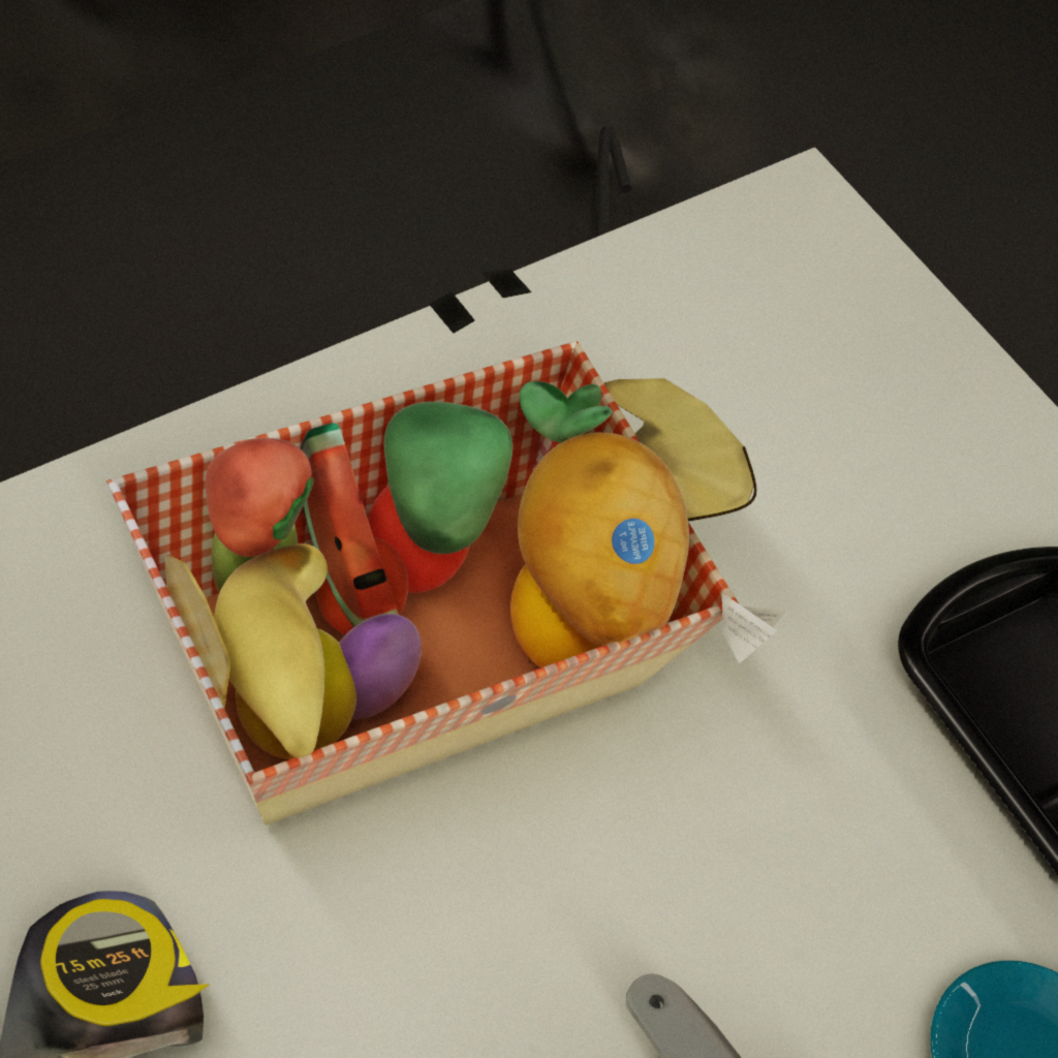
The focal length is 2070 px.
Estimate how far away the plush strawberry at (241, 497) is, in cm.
98.4
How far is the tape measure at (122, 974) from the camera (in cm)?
89.9
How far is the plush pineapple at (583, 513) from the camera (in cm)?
101.0
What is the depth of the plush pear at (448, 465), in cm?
104.2
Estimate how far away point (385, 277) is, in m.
2.244
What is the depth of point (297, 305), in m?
2.201
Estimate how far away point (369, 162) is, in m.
2.336
